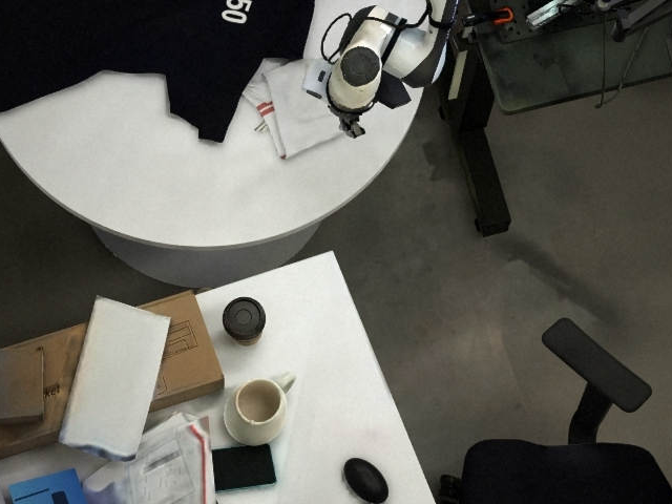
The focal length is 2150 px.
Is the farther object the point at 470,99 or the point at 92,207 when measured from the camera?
the point at 470,99

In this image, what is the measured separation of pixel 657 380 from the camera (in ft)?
16.009

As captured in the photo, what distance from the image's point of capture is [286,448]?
4.025 m

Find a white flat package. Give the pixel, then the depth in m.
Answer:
(126, 337), 3.975 m

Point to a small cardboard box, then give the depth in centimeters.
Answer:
(13, 372), 391.0 centimeters

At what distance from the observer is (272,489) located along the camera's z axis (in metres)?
3.998

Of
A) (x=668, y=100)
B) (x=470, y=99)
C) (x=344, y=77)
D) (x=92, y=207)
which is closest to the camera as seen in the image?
(x=344, y=77)

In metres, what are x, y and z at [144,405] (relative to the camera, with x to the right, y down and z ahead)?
(-0.352, 0.283, 3.950)

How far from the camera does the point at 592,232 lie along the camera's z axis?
498.9cm

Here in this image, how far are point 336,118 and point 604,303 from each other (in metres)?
1.006

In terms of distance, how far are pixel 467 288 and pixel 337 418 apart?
0.957 metres

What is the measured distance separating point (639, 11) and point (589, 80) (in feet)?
1.227

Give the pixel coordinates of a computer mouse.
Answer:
(374, 491)

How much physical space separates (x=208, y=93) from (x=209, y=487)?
80.6 centimetres

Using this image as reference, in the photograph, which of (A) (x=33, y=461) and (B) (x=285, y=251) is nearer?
(A) (x=33, y=461)

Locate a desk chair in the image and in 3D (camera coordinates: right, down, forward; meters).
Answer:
(613, 381), at (0.535, 0.250, 4.134)

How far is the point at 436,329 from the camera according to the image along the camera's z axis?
4.893 m

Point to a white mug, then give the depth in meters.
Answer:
(258, 402), 4.050 meters

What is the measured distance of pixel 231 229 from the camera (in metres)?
4.159

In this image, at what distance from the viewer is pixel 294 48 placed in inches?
168.44

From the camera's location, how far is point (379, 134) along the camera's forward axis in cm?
424.0

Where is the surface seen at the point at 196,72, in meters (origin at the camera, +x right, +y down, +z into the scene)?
(-0.275, -0.354, 4.251)
